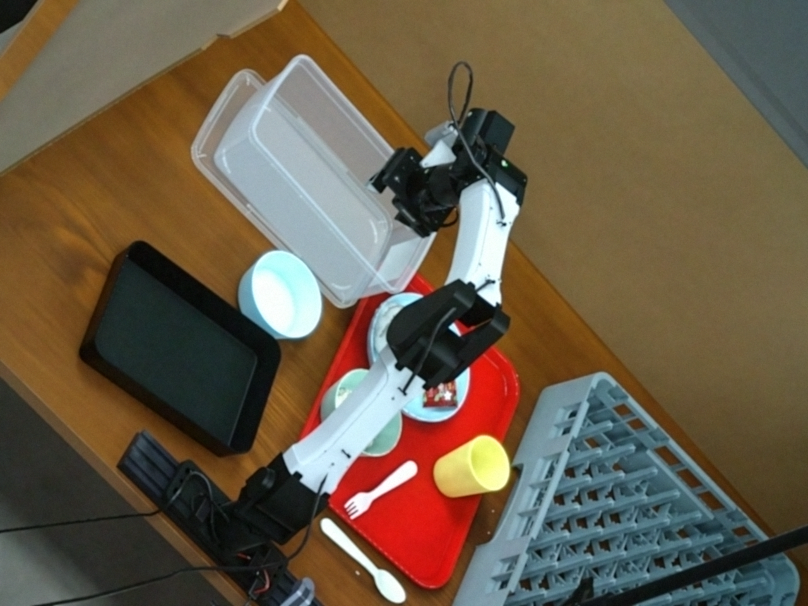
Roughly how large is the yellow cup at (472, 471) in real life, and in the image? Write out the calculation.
Real size ≈ 10.3 cm
Edge pixels: (440, 490), (505, 453)
Apparent size = √((505 − 440)² + (490 − 453)²) = 75 px
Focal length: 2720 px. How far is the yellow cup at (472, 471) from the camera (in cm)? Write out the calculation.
Depth = focal length × real size ÷ apparent size = 2720 × 10.3 ÷ 75 = 373.5 cm
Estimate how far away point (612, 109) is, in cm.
376.2
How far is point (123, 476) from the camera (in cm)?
338.4
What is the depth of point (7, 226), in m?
3.370
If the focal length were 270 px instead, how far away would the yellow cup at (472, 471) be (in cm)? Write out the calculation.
Depth = focal length × real size ÷ apparent size = 270 × 10.3 ÷ 75 = 37.1 cm
